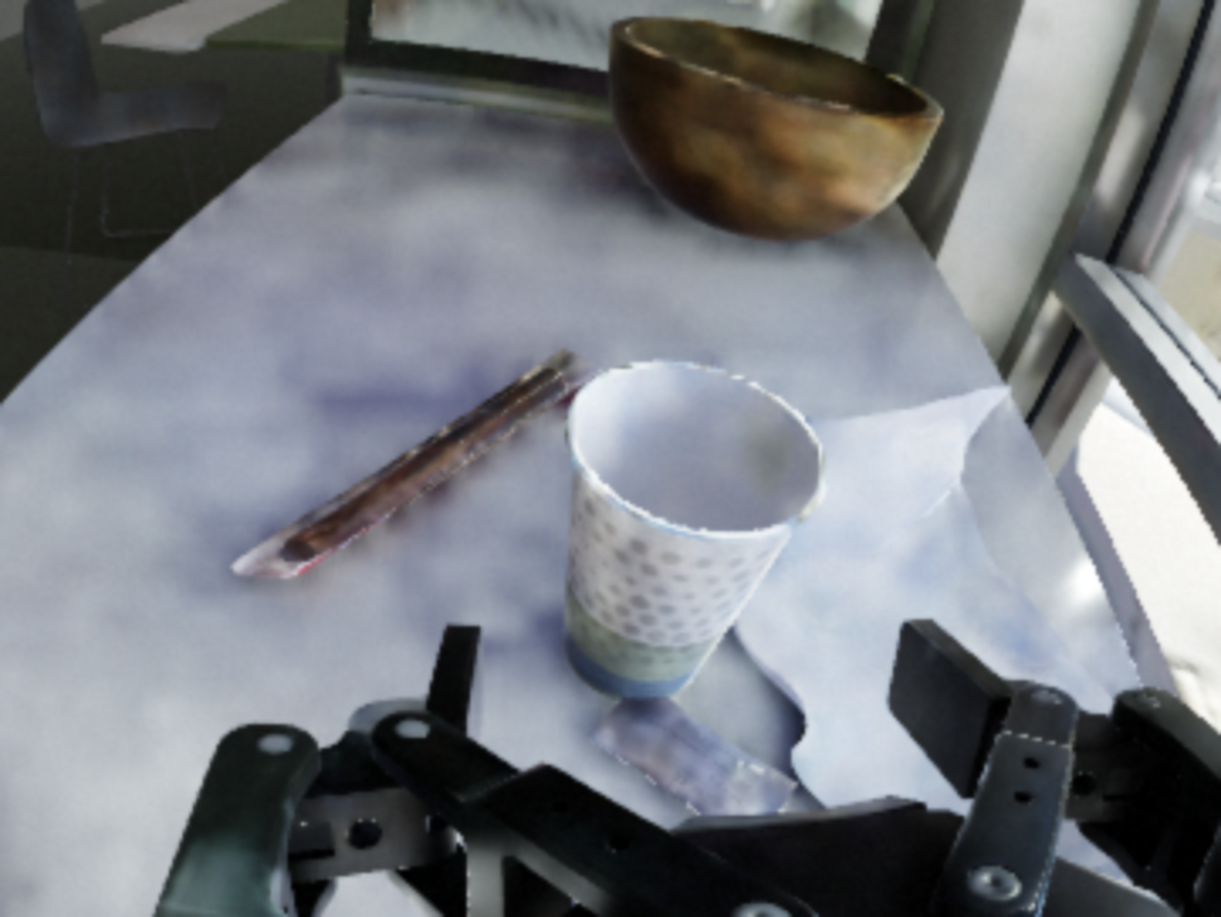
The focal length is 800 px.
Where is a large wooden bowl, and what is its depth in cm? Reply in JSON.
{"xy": [715, 150], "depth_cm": 57.9}
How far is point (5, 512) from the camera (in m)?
0.324
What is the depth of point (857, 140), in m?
0.551
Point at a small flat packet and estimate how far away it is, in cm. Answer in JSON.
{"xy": [688, 746], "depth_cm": 28.5}
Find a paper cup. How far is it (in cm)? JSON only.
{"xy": [671, 576], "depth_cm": 24.3}
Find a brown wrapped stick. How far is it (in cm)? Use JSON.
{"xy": [417, 461], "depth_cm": 37.9}
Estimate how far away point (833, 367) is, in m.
0.529
